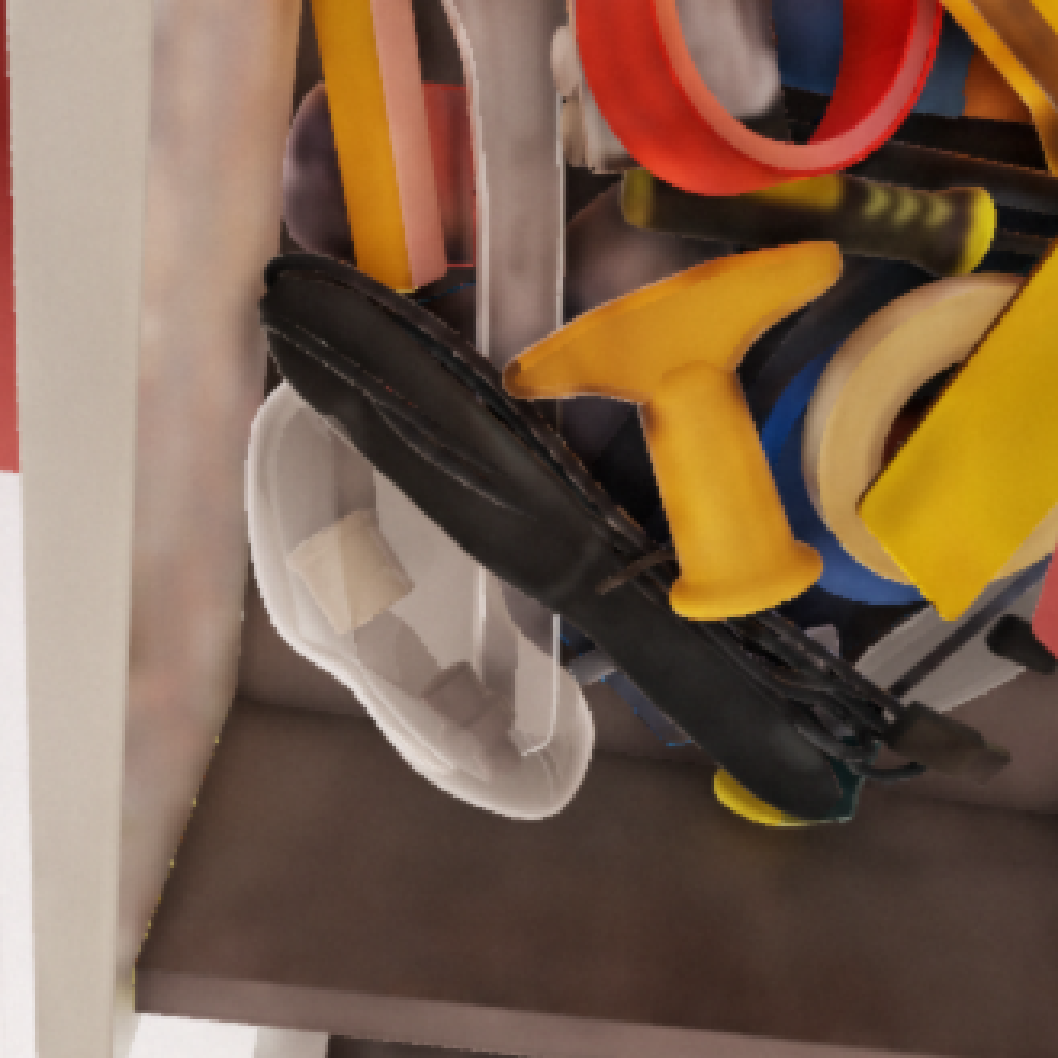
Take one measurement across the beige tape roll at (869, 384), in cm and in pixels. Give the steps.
Actual span ≈ 6.1 cm
Edges: (842, 543), (939, 279)
Apparent span = √((939 - 842)² + (543 - 279)²) = 281 px
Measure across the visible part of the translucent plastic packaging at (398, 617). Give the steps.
Actual span ≈ 12.2 cm
Edges: (247, 466), (575, 794)
Apparent span = √((575 - 247)² + (794 - 466)²) = 464 px
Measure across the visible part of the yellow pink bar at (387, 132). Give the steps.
Actual span ≈ 2.1 cm
Edges: (335, 140), (427, 127)
Apparent span = √((427 - 335)² + (140 - 127)²) = 93 px
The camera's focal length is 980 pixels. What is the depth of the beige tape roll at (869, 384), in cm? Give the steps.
Depth = focal length × actual span / apparent span = 980 × 6.1 / 281 = 21.3 cm
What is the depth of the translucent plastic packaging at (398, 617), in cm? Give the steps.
Depth = focal length × actual span / apparent span = 980 × 12.2 / 464 = 25.8 cm
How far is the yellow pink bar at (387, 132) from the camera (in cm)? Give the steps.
Depth = focal length × actual span / apparent span = 980 × 2.1 / 93 = 22.1 cm
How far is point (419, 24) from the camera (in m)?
0.226
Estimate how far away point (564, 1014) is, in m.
0.232
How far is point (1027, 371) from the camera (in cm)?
21.2
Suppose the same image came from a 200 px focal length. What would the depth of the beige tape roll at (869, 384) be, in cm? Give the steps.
Depth = focal length × actual span / apparent span = 200 × 6.1 / 281 = 4.3 cm
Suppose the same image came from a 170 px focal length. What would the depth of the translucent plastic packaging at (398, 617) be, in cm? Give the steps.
Depth = focal length × actual span / apparent span = 170 × 12.2 / 464 = 4.5 cm
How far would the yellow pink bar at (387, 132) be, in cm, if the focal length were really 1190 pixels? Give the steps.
Depth = focal length × actual span / apparent span = 1190 × 2.1 / 93 = 26.9 cm
